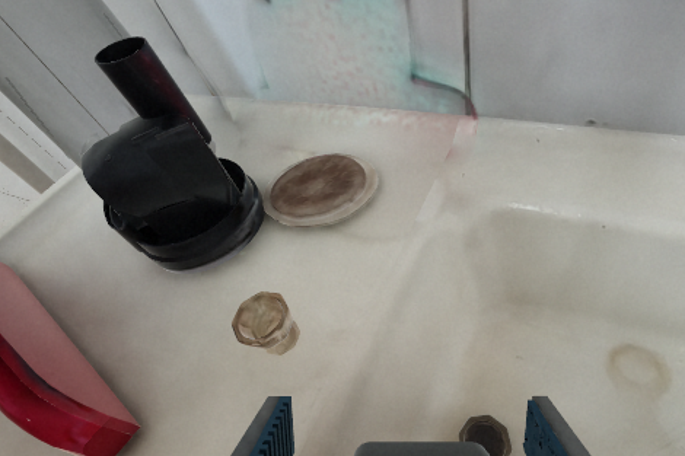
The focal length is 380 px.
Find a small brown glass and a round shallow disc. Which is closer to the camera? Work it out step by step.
Small brown glass: at (251, 327), depth ~ 23.7 cm
Round shallow disc: at (286, 197), depth ~ 31.2 cm
Compare the depths: 23.7 < 31.2
Closer: small brown glass
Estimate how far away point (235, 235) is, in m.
0.292
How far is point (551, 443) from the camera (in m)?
0.120
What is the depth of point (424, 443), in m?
0.066
